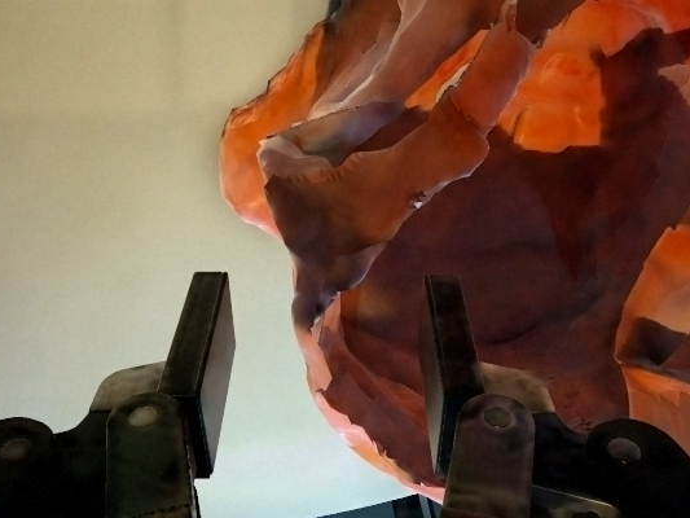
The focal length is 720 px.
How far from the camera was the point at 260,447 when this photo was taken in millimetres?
507

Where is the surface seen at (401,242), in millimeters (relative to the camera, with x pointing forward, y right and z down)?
(358, 28, -8)

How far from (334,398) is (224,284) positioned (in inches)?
3.50

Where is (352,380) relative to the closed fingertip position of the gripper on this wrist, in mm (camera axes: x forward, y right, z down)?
(85, 7, 31)

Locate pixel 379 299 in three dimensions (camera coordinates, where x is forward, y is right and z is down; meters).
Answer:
(0.363, 0.018, 0.021)

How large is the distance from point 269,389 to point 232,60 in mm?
236

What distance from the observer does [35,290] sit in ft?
1.185

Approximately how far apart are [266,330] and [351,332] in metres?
0.073

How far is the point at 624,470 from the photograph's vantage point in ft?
0.341

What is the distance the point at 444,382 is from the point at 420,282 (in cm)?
24.5

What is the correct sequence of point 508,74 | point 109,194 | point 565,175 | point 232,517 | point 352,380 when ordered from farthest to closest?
point 232,517
point 565,175
point 109,194
point 352,380
point 508,74

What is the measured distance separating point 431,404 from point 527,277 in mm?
259

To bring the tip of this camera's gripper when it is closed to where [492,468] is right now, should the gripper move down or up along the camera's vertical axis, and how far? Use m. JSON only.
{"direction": "down", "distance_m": 0.020}

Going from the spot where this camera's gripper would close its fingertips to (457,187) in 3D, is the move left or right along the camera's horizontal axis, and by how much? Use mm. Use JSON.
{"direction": "right", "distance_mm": 58}

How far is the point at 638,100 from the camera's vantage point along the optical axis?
306 millimetres

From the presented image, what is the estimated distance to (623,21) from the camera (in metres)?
0.283

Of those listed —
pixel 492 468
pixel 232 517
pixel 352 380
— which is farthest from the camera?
pixel 232 517

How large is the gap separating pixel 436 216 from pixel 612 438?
0.246 metres

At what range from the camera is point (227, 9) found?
10.54 inches

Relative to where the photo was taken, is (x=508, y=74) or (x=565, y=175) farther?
(x=565, y=175)

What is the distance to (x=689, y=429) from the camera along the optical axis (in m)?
0.216

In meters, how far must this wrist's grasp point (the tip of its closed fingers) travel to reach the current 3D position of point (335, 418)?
0.050

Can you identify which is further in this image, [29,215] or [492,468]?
[29,215]

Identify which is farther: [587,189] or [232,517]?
[232,517]

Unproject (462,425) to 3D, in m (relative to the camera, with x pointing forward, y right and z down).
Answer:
(0.111, 0.018, 0.026)

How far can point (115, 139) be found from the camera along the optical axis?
11.90 inches

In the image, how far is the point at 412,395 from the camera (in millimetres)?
314
